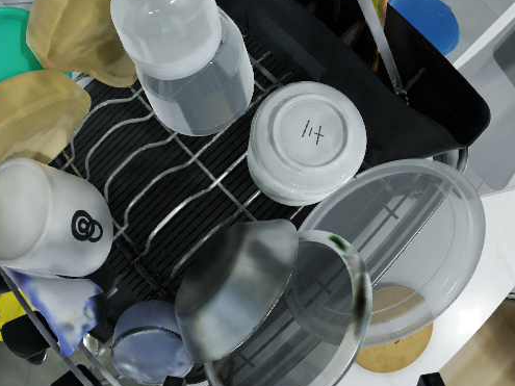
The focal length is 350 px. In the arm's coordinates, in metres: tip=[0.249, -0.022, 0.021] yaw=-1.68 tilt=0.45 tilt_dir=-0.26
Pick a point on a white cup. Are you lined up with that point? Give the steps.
White cup: pixel (300, 136)
Spot straight below the gripper: (289, 323)
Error right in the picture ≈ 0.005 m
Error up in the picture ≈ 0.118 m
Picture right, in the arm's axes = (cos(yaw), sin(yaw)) = (cos(-1.68), sin(-1.68)) = (-0.109, -0.994)
Picture up, in the arm's axes = (-sin(yaw), cos(yaw)) = (0.994, -0.109)
Move = error right × picture right + error up × picture up = 0.005 × (-0.109, -0.994) + 0.118 × (0.994, -0.109) = (0.117, -0.018) m
Goal = tip + move = (0.249, -0.022) + (0.117, -0.018) = (0.366, -0.040) m
Distance to move = √(0.117² + (-0.018)²) = 0.118 m
Lined up (within 0.02 m)? 0.118 ≥ 0.02, so no
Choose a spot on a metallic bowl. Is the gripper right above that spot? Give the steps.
Metallic bowl: pixel (224, 286)
Spot straight below the gripper: (289, 323)
Error right in the picture ≈ -0.039 m
Error up in the picture ≈ 0.026 m
Picture right, in the arm's axes = (cos(yaw), sin(yaw)) = (cos(-1.68), sin(-1.68)) = (-0.109, -0.994)
Picture up, in the arm's axes = (-sin(yaw), cos(yaw)) = (0.994, -0.109)
Move = error right × picture right + error up × picture up = -0.039 × (-0.109, -0.994) + 0.026 × (0.994, -0.109) = (0.030, 0.036) m
Goal = tip + move = (0.249, -0.022) + (0.030, 0.036) = (0.279, 0.014) m
Distance to move = √(0.030² + 0.036²) = 0.047 m
Lined up (within 0.02 m)? 0.047 ≥ 0.02, so no
